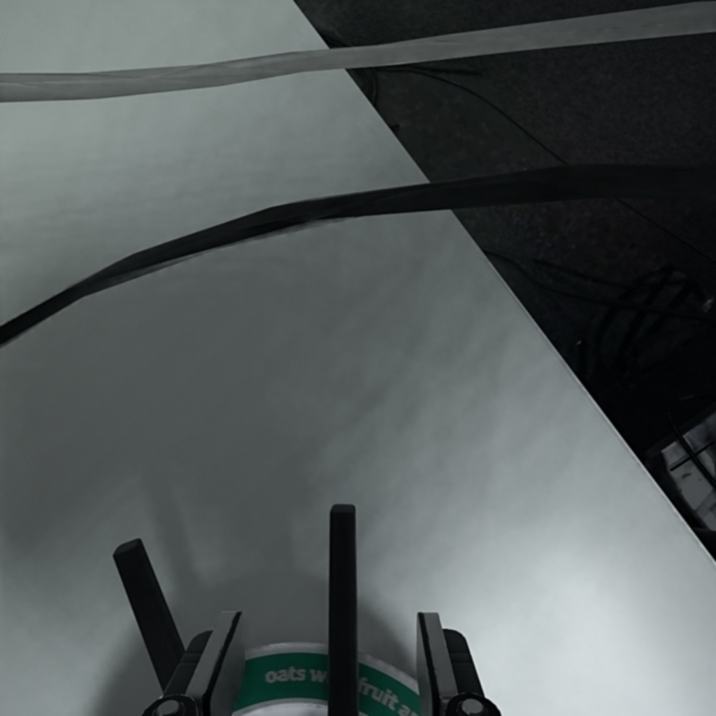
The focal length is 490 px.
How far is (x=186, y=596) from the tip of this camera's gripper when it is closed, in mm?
116

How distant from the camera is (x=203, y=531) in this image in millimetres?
247

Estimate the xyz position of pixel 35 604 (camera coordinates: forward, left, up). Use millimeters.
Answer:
(239, 158, -121)

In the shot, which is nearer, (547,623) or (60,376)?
(547,623)

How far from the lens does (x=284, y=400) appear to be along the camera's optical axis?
0.263m

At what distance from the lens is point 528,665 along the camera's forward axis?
0.757 ft

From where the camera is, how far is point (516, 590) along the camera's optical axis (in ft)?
0.783

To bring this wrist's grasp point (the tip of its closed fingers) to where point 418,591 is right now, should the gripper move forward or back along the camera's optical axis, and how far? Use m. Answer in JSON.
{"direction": "forward", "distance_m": 0.082}

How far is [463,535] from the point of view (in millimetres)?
245

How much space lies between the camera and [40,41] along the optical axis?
12.77 inches

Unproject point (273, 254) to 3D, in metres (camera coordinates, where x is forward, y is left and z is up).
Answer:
(0.285, 0.049, 0.061)

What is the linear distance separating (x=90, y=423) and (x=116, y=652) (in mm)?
113

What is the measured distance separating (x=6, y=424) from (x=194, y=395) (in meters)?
0.101

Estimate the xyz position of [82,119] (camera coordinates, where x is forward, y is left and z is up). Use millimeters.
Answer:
(309, 175, 151)

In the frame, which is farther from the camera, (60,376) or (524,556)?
(60,376)

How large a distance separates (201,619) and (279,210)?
0.779ft

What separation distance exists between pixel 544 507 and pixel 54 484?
25.3 centimetres

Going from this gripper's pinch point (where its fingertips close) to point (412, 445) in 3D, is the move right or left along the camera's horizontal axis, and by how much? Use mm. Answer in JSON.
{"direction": "right", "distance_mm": 37}

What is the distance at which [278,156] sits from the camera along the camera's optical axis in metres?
0.301

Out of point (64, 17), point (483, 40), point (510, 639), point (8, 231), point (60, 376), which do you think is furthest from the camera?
point (64, 17)

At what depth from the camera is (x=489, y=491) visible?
0.250 meters

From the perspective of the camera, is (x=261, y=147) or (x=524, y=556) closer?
(x=524, y=556)

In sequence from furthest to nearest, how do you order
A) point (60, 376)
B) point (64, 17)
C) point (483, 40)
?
point (64, 17) > point (60, 376) > point (483, 40)

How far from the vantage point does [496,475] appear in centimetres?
25.2

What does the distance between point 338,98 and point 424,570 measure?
0.284 m

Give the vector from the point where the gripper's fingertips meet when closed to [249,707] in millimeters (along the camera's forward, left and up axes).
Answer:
(29, 33, -45)

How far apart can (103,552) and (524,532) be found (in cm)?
21.2
